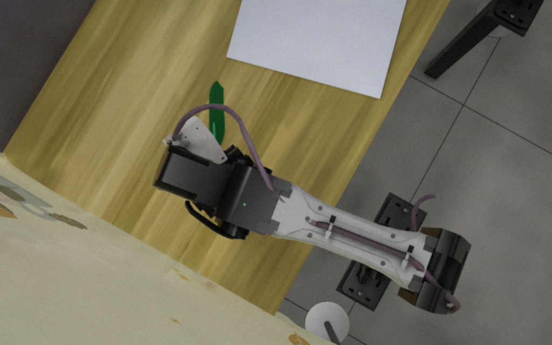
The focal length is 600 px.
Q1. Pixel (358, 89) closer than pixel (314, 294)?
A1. yep

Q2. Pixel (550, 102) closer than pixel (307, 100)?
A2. nope

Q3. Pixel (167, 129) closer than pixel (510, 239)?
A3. yep

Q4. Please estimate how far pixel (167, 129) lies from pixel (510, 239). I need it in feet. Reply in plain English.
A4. It's about 4.0 ft.

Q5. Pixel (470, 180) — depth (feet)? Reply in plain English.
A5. 6.1 ft, roughly.

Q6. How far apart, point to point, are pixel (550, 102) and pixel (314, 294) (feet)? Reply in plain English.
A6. 3.1 ft or so.

